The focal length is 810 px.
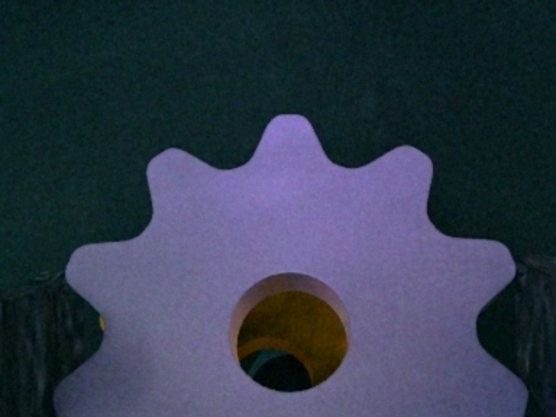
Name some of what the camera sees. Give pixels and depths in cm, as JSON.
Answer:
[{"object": "purple gear", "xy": [278, 230], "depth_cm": 9.5}]

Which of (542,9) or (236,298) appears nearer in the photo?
(236,298)

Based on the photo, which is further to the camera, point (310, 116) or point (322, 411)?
point (310, 116)

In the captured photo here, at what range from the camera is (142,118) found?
153 millimetres

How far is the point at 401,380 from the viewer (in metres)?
0.088

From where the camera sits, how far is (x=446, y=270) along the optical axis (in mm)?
92

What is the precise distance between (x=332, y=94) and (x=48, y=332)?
3.28 inches

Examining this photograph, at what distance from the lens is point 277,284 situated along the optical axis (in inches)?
3.82

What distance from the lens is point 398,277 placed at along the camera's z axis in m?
0.092

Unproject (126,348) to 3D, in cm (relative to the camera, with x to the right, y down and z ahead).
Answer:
(-1.7, 1.6, 9.1)

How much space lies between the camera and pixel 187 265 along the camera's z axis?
0.094 m

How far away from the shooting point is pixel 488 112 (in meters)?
0.152

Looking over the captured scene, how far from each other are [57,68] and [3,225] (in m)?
0.033

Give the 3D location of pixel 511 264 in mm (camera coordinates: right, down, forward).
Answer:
(27, 6, 92)

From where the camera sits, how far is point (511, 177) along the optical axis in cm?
14.7

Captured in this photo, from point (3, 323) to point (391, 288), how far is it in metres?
0.042

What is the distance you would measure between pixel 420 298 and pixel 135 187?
0.236 ft
